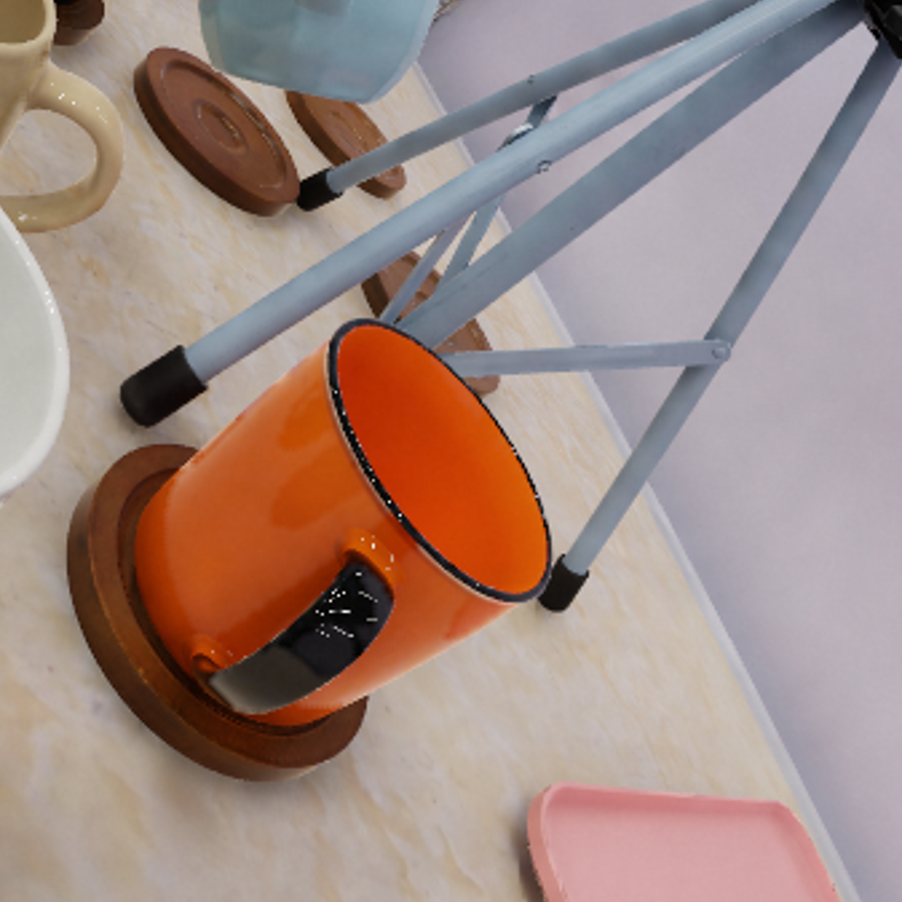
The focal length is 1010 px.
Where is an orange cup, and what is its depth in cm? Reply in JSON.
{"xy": [287, 571], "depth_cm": 23.8}
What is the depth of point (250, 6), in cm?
26.8
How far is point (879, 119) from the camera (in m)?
0.764
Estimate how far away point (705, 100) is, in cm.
38.3
